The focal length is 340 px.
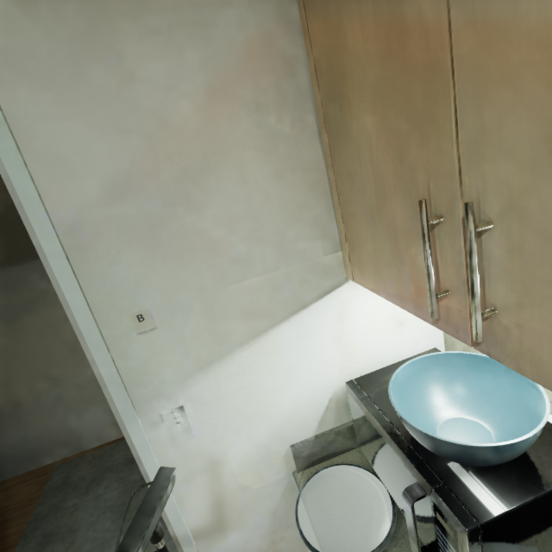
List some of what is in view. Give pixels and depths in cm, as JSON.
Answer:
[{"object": "blue bowl", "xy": [446, 406], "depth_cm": 81.9}]

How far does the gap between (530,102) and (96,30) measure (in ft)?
2.588

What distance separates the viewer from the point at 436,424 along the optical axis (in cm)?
79.0

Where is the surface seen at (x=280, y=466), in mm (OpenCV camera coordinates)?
(15, 615, 1085)

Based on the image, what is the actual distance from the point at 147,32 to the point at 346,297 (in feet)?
2.641

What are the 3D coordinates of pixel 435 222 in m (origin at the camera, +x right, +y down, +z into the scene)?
(0.247, -0.084, 0.521)

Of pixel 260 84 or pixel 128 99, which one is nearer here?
pixel 128 99

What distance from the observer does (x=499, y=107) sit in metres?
0.382

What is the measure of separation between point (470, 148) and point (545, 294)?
203mm

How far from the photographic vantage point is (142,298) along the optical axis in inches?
33.30

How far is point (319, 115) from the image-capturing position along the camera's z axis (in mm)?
832

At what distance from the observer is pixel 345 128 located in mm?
730

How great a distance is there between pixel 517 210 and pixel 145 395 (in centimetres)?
91.3

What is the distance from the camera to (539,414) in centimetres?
65.5

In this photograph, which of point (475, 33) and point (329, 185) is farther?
point (329, 185)

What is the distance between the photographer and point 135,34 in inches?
27.86

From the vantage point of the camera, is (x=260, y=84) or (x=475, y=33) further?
(x=260, y=84)

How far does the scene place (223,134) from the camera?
0.798 metres
